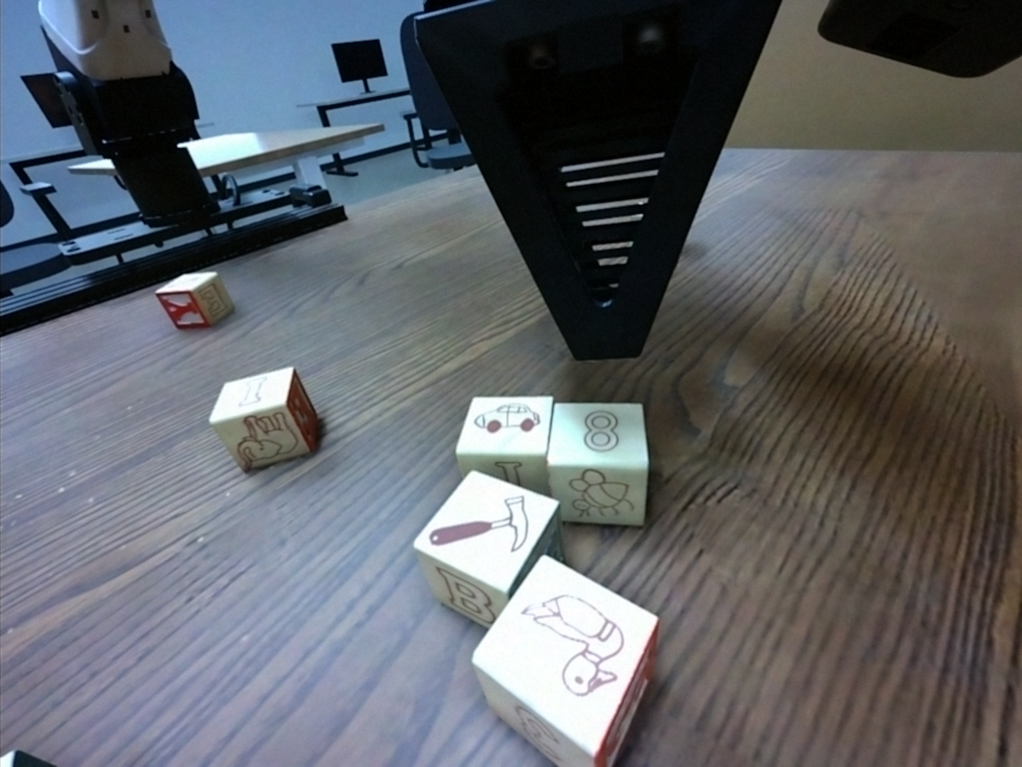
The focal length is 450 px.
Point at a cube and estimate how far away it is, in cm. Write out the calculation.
Position in the image: (609, 474)
Endpoints: (597, 403), (597, 523)
Span in pixels = 523 − 403 = 120 px
Actual span ≈ 4.0 cm
Distance = focal length × actual span / span in pixels = 450 × 4.0 / 120 = 15.0 cm
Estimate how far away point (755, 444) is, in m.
0.17
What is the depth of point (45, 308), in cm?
38.2
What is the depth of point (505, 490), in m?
0.13
